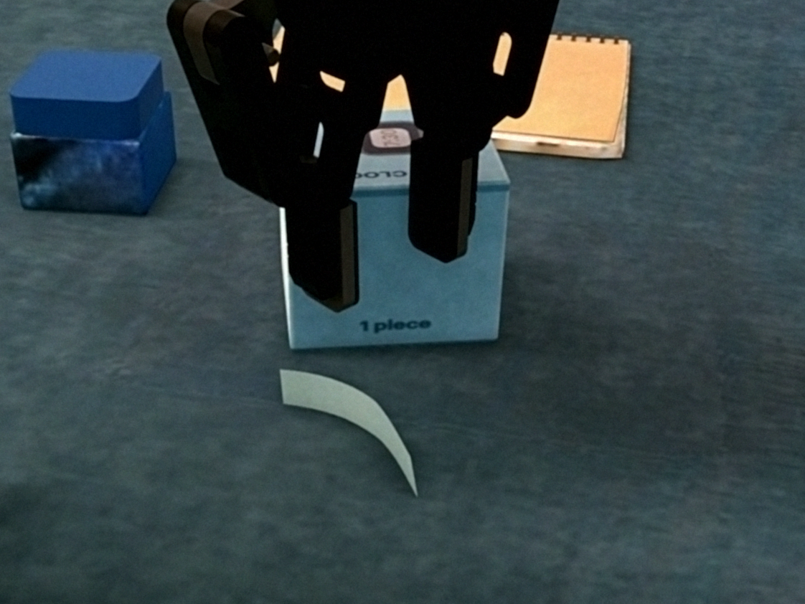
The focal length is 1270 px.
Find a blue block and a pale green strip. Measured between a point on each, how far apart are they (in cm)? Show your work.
Blue block: at (63, 113), depth ~ 56.6 cm
Pale green strip: at (295, 394), depth ~ 46.5 cm
Offset in the image plane ~ 16.6 cm
Depth offset = 56.6 - 46.5 = 10.1 cm
Total distance = sqrt(offset in the image plane**2 + depth offset**2) = sqrt(16.6**2 + 10.1**2) = 19.4 cm
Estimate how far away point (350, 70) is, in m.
0.350
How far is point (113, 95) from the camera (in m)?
0.565
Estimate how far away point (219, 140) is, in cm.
35.8
